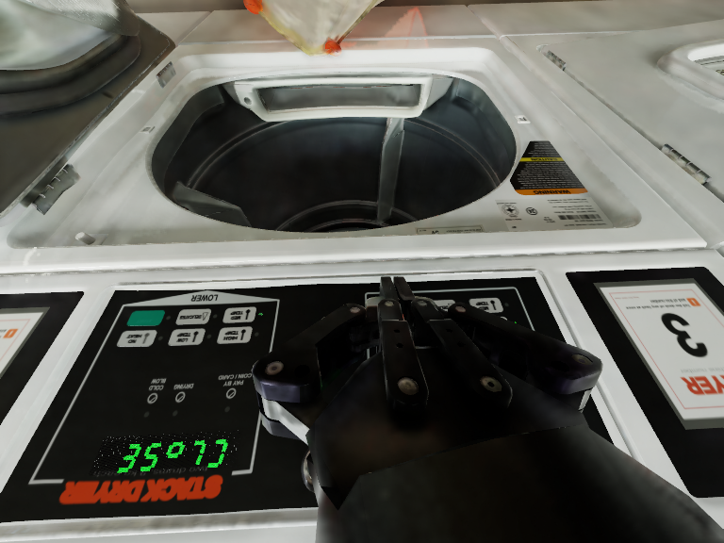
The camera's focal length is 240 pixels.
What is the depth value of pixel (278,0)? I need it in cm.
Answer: 45.5cm or so.
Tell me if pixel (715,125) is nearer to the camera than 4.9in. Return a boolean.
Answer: False
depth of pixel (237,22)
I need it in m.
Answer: Somewhere near 0.587m.
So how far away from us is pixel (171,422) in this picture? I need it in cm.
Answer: It's roughly 14.6cm from the lens.
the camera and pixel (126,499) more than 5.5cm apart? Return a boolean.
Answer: True
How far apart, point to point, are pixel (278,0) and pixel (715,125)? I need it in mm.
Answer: The distance is about 688mm.
